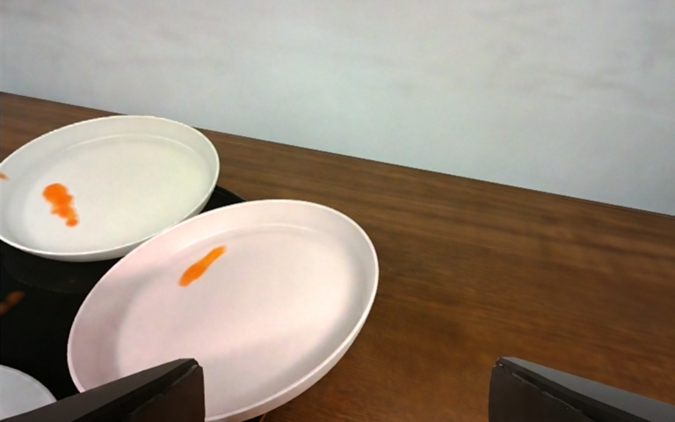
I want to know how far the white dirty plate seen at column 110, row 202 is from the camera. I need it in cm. 35
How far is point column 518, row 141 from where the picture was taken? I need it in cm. 46
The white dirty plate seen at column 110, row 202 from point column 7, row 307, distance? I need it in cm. 11
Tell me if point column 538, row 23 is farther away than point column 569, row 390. yes
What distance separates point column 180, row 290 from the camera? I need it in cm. 28
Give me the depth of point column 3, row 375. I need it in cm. 21
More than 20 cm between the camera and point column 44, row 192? yes
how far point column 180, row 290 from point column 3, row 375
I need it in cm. 10
